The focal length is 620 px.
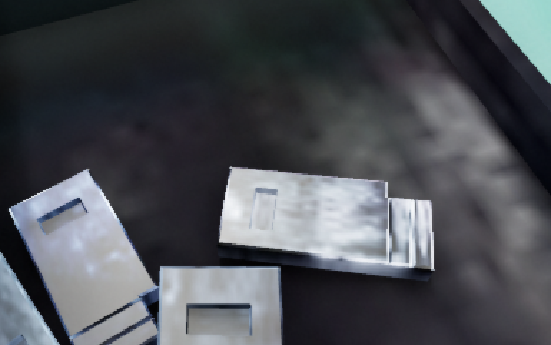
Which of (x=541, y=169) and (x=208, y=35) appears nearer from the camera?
(x=541, y=169)

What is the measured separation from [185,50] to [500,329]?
0.321 feet

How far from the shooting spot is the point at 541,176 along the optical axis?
0.458 feet

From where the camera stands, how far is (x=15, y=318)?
114 millimetres

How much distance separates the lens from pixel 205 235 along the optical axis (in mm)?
131

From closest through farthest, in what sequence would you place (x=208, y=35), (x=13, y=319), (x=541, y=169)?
(x=13, y=319) → (x=541, y=169) → (x=208, y=35)

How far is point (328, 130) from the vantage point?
0.483ft

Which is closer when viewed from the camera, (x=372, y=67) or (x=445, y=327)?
(x=445, y=327)

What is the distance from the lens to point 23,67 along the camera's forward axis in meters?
0.16

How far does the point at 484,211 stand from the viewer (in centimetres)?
13.6

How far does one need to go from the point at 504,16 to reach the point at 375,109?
2.07 inches

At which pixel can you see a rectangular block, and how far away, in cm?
(252, 231), 12.5 cm

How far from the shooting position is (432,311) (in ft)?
0.40

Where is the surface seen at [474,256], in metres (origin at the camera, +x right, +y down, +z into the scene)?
(0.040, 0.017, 0.130)

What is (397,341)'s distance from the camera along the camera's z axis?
12.0 cm

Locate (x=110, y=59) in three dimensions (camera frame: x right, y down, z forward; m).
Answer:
(-0.043, -0.030, 0.160)

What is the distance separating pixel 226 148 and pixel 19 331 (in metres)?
0.06

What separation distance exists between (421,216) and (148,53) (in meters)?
0.08
